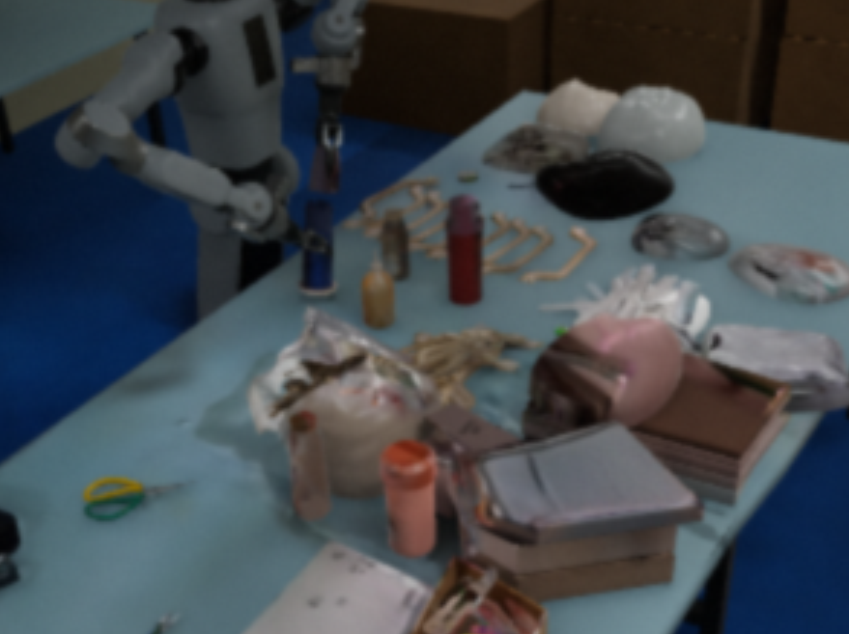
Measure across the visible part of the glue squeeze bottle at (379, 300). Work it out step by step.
True span ~ 12.5 cm
Edges: (379, 272), (379, 329)
Apparent span = 329 - 272 = 57 px
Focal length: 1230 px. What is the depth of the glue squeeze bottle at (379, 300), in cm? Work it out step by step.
Distance = focal length * true span / apparent span = 1230 * 12.5 / 57 = 269.7 cm
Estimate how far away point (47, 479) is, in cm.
228.8
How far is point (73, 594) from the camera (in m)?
2.021
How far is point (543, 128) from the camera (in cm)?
328.3
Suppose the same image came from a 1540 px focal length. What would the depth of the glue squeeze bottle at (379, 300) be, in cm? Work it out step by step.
Distance = focal length * true span / apparent span = 1540 * 12.5 / 57 = 337.7 cm
